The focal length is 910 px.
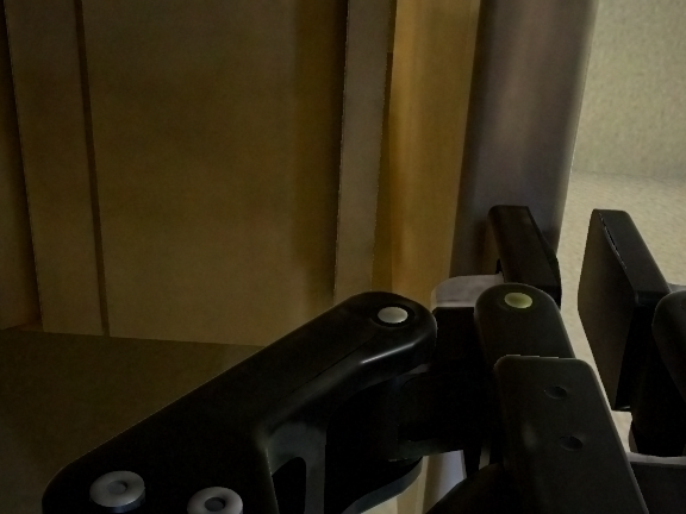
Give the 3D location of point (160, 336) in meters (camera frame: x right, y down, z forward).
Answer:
(-0.094, 0.041, 0.471)

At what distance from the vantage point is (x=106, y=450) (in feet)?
0.309

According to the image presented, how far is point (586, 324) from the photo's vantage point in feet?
0.551

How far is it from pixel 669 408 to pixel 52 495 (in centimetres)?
8.6

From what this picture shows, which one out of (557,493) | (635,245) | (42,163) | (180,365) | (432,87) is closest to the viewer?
(557,493)

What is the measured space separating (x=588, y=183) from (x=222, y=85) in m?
0.645

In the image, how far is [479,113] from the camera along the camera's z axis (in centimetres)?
16.3

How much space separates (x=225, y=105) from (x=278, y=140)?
28 millimetres

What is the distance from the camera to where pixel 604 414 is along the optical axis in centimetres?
9.6

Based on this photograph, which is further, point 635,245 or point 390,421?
point 635,245

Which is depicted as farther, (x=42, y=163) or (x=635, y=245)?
(x=42, y=163)

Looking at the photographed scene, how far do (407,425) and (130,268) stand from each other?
34.9 cm

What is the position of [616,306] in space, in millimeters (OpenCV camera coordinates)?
(45, 8, 146)

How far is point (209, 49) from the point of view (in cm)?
40.2

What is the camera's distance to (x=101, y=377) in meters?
0.583

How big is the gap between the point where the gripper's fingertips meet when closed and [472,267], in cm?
1.6

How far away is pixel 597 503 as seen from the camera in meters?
0.083

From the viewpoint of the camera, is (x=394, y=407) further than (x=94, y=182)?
No

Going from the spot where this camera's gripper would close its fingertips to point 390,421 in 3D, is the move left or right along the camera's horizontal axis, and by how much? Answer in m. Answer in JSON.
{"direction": "left", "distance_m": 0.034}

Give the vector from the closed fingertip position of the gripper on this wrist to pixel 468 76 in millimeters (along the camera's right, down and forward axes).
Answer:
(-17, -32, -6)

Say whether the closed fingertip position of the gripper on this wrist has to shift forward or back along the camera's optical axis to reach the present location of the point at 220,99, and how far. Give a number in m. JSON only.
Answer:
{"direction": "forward", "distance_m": 0.239}

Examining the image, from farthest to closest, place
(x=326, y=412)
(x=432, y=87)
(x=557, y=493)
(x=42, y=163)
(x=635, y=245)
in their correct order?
(x=42, y=163) → (x=432, y=87) → (x=635, y=245) → (x=326, y=412) → (x=557, y=493)

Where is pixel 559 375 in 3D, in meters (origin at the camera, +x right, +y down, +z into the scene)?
(0.025, 0.013, 0.102)

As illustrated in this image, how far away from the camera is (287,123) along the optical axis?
0.415 m

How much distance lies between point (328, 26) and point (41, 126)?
14.0 cm

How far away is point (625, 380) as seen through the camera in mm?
142

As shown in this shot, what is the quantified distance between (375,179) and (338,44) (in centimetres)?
6.4
